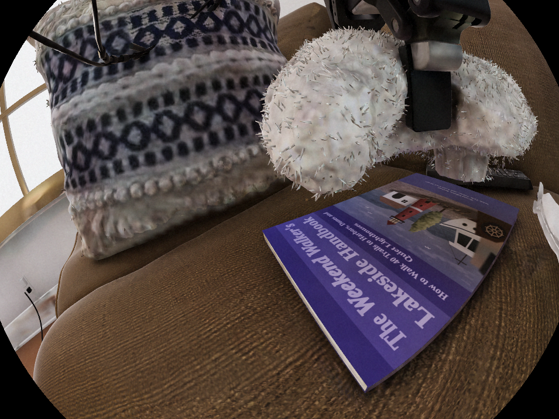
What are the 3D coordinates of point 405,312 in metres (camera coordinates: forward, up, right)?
(0.083, -0.052, 0.063)

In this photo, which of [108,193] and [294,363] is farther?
[108,193]

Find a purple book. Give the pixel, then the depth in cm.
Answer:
[415,234], 13.5 cm

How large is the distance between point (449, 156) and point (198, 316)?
18.7 cm

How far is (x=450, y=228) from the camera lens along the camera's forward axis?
12.7cm

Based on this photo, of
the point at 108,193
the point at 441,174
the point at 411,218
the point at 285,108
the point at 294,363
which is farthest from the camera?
the point at 108,193

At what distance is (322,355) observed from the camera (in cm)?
9.0

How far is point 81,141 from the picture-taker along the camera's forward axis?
0.162 meters

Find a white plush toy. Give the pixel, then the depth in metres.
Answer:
[343, 115], 0.048 metres

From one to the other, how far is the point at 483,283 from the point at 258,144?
0.302 m

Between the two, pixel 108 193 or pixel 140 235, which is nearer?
pixel 108 193

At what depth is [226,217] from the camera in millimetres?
299

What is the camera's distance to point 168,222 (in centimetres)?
24.8

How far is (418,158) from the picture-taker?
0.266 m

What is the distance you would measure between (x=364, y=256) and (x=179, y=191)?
0.219m

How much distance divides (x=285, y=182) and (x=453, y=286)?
0.959 ft

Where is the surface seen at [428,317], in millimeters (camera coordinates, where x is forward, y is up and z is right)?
(75, -54, 73)

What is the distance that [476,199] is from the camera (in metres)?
0.149

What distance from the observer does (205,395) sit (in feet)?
0.222
